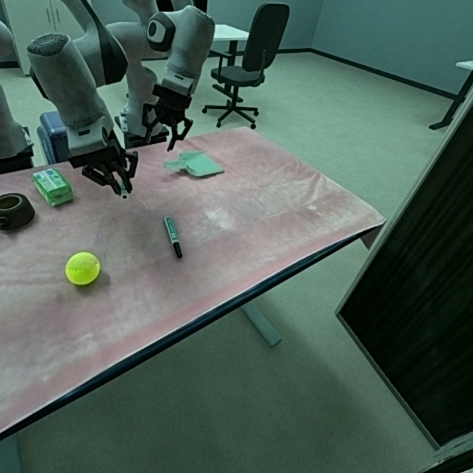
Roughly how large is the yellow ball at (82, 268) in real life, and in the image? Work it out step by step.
Physical size ≈ 6.5 cm
Edge pixels: (82, 252), (82, 284)
Apparent size = 284 − 252 = 32 px
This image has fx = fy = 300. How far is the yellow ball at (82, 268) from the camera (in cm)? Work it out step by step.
Depth = focal length × physical size / apparent size = 300 × 6.5 / 32 = 60.9 cm
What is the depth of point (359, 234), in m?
0.885
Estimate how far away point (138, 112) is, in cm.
114.8
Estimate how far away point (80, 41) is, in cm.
58.2
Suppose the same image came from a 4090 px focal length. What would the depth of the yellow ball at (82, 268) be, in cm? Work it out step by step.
Depth = focal length × physical size / apparent size = 4090 × 6.5 / 32 = 830.8 cm
